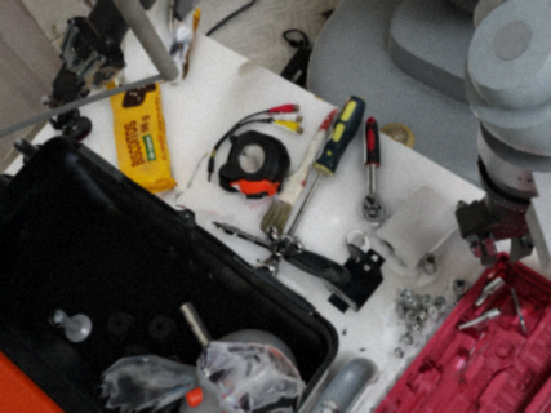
So how far away from us is the black bracket at 350,289 in this picture?
Seen from the camera, the black bracket at 350,289 lies at a depth of 75.7 cm.

Let me know the depth of the ratchet wrench at 378,214.
The camera is separated from the ratchet wrench at 378,214 by 76.7 cm.

Work out which of point 109,241 and point 471,54 is closer to the camera.
Comparing point 109,241 with point 471,54, the nearer to the camera is point 471,54.

How far is point 275,191 beyond point 514,69 as seen from the camera?
Along the optical axis, point 275,191 lies beyond point 514,69 by 47.0 cm.

Which is more close to camera, the black tape measure at 266,159 or point 341,391?
Looking at the black tape measure at 266,159 and point 341,391, what sits nearer the lens is point 341,391.

The paint brush at 287,196 — depth?
The paint brush at 287,196 appears at a camera distance of 80.9 cm.

How far does the camera sit from point 399,247?
The depth at point 399,247 is 74.8 cm.

